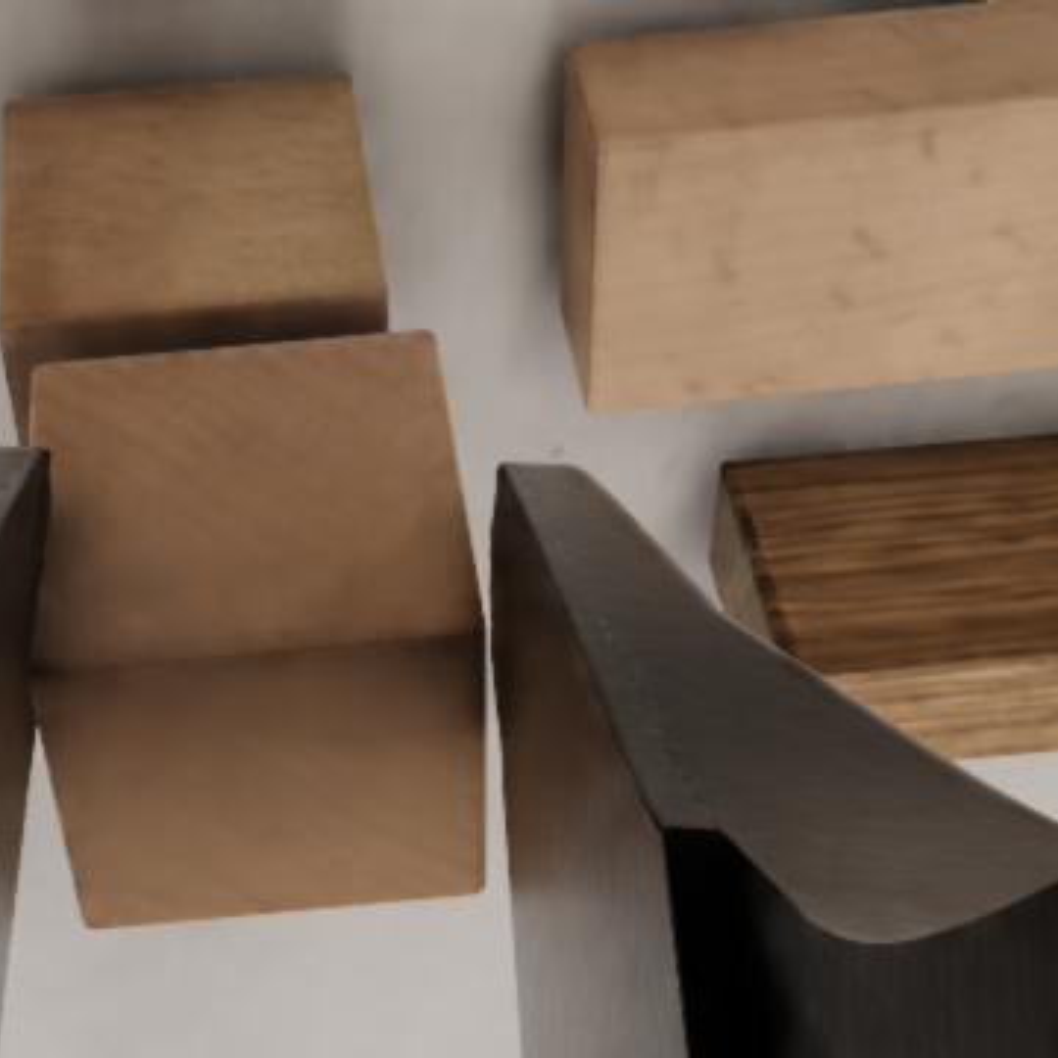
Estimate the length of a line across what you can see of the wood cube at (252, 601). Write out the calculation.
Physical size ≈ 4.1 cm
Edges: (230, 346), (281, 913)
Apparent size = √((281 − 230)² + (913 − 346)²) = 569 px
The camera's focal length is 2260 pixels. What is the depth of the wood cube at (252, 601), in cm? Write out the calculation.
Depth = focal length × physical size / apparent size = 2260 × 4.1 / 569 = 16.3 cm
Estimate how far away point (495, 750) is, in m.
0.261
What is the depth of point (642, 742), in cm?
9.5
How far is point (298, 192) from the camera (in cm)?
18.0
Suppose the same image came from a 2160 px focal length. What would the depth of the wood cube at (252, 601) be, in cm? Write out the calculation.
Depth = focal length × physical size / apparent size = 2160 × 4.1 / 569 = 15.6 cm
